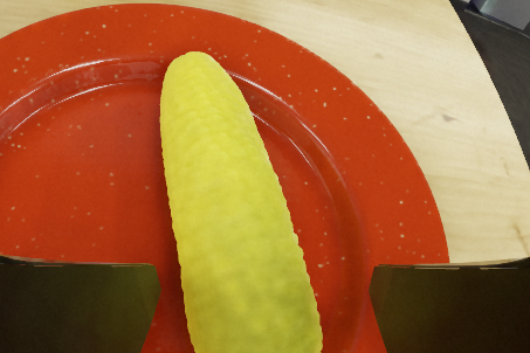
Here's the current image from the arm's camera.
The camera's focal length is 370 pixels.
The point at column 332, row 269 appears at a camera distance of 151 millimeters.
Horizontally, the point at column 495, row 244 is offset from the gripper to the right.
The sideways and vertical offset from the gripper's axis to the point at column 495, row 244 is 134 millimeters to the right and 50 millimeters down.
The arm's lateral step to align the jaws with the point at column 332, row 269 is 29 millimeters to the right.
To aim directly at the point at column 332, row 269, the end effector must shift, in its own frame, down.
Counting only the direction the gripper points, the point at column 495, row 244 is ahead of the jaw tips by 63 millimeters.
